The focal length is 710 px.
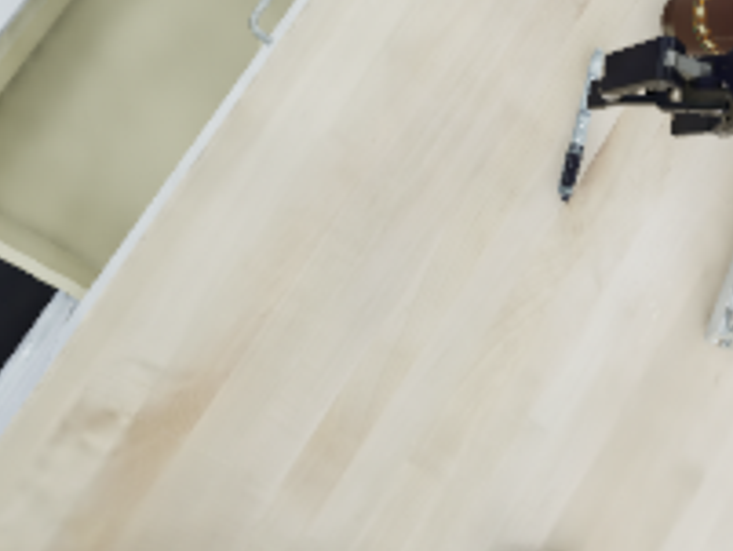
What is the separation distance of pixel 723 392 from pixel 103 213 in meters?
0.674

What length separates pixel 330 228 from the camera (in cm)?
55.8

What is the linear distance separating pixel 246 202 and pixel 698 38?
1.314 feet

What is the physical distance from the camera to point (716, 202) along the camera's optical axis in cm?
66.3

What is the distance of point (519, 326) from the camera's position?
62.8 cm

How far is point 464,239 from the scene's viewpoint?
0.594m

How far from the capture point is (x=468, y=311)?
610 mm

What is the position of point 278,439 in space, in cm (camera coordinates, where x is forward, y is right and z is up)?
(58.6, -6.5, -11.9)

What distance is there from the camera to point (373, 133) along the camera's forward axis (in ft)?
1.807

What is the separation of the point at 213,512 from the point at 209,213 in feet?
0.752

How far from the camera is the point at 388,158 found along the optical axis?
0.559m

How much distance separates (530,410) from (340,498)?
0.180m

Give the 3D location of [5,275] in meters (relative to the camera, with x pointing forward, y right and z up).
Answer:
(1.316, -0.638, 0.019)

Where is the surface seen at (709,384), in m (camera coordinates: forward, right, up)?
(0.706, 0.338, -0.098)

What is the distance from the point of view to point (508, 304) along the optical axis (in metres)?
0.620

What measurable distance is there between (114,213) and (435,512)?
1.509 ft

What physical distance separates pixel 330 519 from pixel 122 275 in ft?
0.852

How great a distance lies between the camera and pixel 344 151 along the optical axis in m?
0.547

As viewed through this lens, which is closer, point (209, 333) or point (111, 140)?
point (209, 333)
